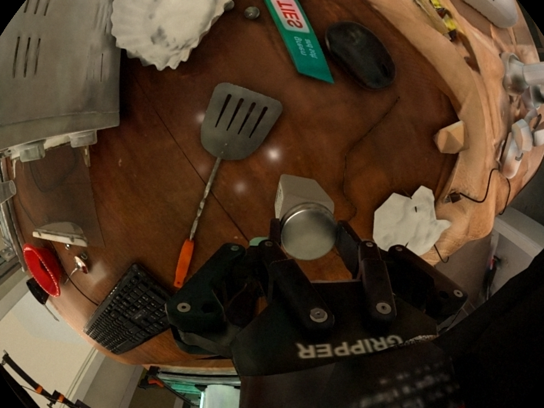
how far is the black computer mouse seen at [379, 64] from the red bowl seen at [41, 264] in real life Answer: In the real scene, the red bowl seen at [41, 264] and the black computer mouse seen at [379, 64] are separated by 767 millimeters, point to point.
how far is the flat green packet seen at [295, 41] from the black keyboard seen at [140, 313] in real life Answer: In the real scene, the black keyboard seen at [140, 313] and the flat green packet seen at [295, 41] are separated by 499 millimeters, point to point.
how far is pixel [226, 353] from the spatula seen at [237, 149] in real life Answer: In the real scene, the spatula seen at [237, 149] and pixel [226, 353] are separated by 208 millimeters, point to point.
how far is the round metal lid seen at [307, 230] from pixel [229, 115] in real life Answer: In the real scene, pixel [229, 115] and the round metal lid seen at [307, 230] are separated by 140 millimeters, point to point.
how far is pixel [245, 31] from pixel [250, 201] in real life Answer: In the real scene, pixel [250, 201] and pixel [245, 31] are separated by 207 millimeters, point to point.
how far is pixel [207, 15] from pixel [189, 287] in real life Answer: In the real scene, pixel [189, 287] and pixel [207, 15] are separated by 276 millimeters, point to point.
Looking at this photo, what's the depth of the round metal lid seen at [307, 230]? Answer: The z-distance from the camera to the round metal lid seen at [307, 230] is 153 millimeters.
What's the distance from my viewpoint to pixel [241, 239]? Answer: Pixel [241, 239] has a depth from the camera of 290 millimeters.
